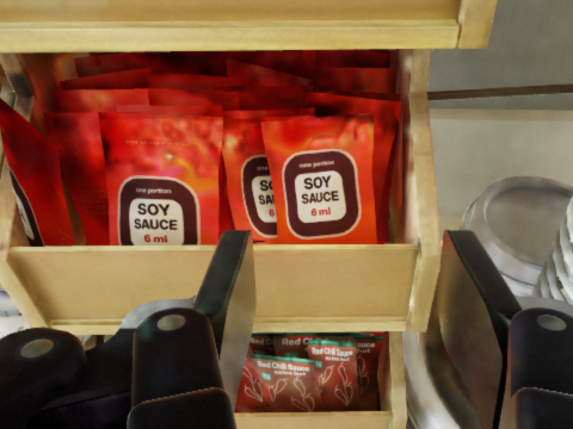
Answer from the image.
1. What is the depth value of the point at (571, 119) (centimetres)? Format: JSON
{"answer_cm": 38.5}
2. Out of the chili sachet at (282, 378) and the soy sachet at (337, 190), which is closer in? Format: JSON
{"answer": "soy sachet"}
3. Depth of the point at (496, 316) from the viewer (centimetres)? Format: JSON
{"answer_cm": 8.9}
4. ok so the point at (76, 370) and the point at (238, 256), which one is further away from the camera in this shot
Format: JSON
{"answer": "point at (238, 256)"}
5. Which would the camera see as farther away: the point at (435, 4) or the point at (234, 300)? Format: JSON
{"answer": "point at (435, 4)"}
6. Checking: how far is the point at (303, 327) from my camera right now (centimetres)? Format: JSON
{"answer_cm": 22.7}
